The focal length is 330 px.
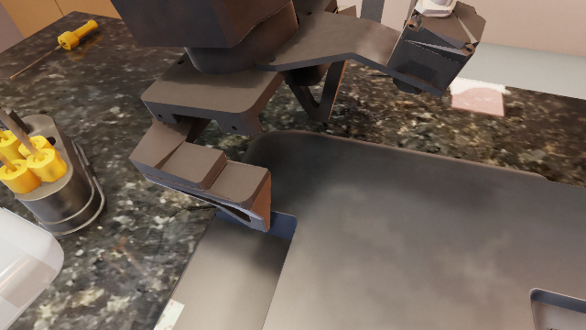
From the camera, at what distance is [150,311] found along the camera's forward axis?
20.6 centimetres

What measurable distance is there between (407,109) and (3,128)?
1.305ft

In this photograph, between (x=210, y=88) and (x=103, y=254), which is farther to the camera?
(x=103, y=254)

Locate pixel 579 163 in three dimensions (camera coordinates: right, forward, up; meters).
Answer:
(0.240, 0.276, 0.001)

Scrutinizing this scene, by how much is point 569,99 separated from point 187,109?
377 mm

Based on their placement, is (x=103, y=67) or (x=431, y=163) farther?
(x=103, y=67)

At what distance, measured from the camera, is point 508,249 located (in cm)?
17.8

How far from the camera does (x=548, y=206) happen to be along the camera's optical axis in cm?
19.8

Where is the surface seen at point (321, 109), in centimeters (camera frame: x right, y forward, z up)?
(2.2, 25.6, 4.3)

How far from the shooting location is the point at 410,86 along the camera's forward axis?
0.447 feet

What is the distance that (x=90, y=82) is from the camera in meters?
0.37

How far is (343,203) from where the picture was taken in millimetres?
201

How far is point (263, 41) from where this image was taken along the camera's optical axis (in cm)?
14.3

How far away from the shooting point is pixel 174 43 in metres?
0.13

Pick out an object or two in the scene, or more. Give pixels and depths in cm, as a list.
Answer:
- yellow handled screwdriver (65, 38): 40.4 cm
- screwdriver holder (68, 207): 22.9 cm

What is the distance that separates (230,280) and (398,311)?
3.91 inches

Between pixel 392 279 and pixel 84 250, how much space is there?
21.0 cm

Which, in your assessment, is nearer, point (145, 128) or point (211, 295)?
point (211, 295)
